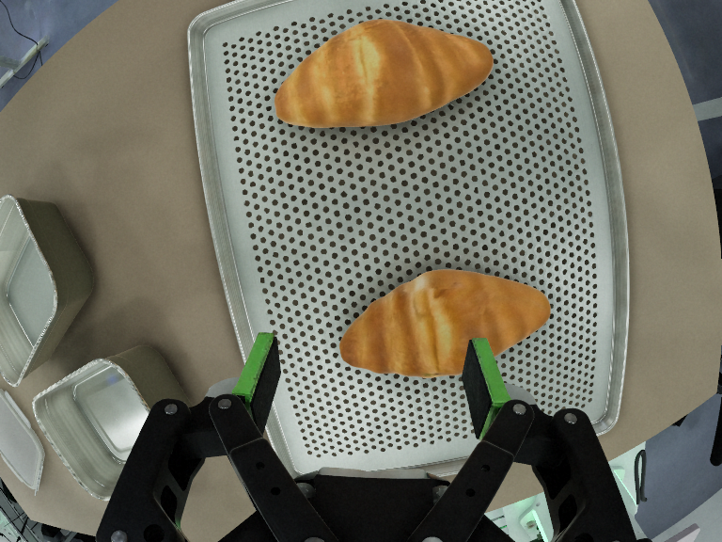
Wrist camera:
Checking: how far is the clear container lid at pixel column 13, row 438 from my camera right now, in cm?
31.4 cm.
Say which is nearer to the lens: the spot at column 248, row 461 or the silver perforated tray at pixel column 233, row 18.
The spot at column 248, row 461.
Camera-to-spot at column 684, row 403 range, in cm?
25.3 cm.
distance from camera to the brown bread at pixel column 434, row 300, in cm?
20.6 cm.
Give me the depth of the spot at column 431, row 294. Answer in cm.
20.9 cm.
Quick check: how far is the brown bread at pixel column 434, row 300 from the spot at column 307, row 341, in cm?
10.4 cm.
